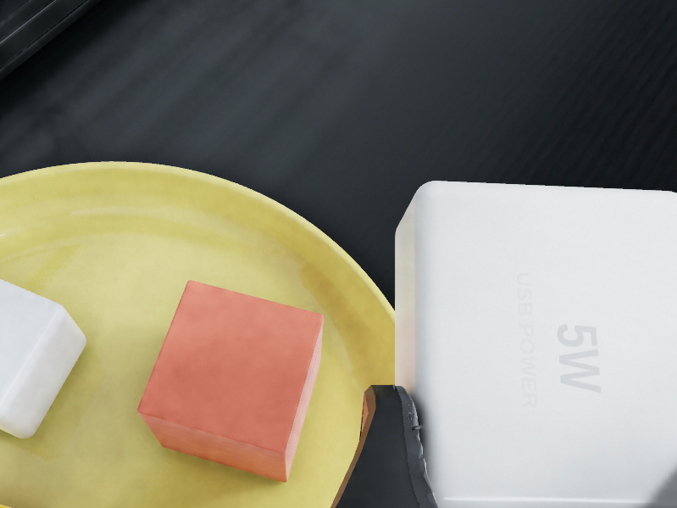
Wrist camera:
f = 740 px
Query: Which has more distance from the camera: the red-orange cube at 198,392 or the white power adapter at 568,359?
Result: the red-orange cube
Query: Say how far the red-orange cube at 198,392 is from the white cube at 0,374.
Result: 2.0 inches
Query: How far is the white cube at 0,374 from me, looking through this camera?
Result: 7.0 inches
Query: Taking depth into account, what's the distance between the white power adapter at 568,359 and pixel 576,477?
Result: 0.6 inches
